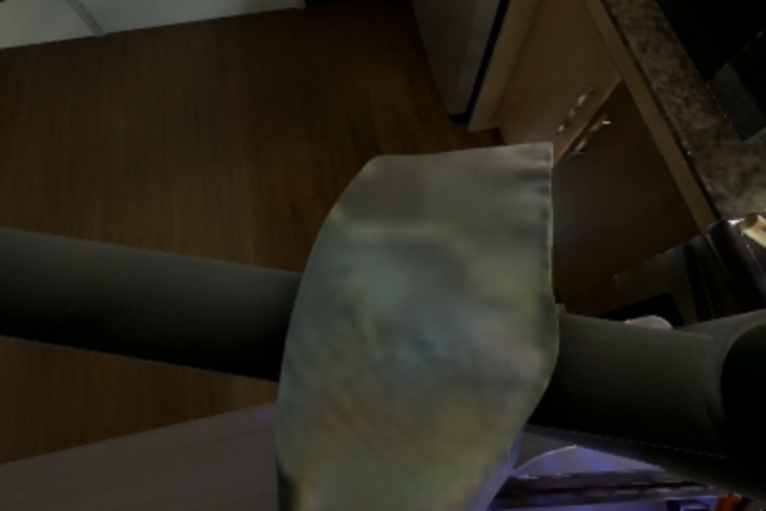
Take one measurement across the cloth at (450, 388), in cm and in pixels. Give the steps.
Real size ≈ 3.7 cm
Endpoints: (279, 388), (545, 388)
Size in pixels = 545 − 279 = 266 px
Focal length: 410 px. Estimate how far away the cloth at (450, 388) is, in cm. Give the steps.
Depth = focal length × real size / size in pixels = 410 × 3.7 / 266 = 5.7 cm
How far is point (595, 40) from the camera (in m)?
0.99
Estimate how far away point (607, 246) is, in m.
1.10
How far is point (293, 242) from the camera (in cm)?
158.6
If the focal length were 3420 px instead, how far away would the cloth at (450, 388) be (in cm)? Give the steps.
Depth = focal length × real size / size in pixels = 3420 × 3.7 / 266 = 47.6 cm
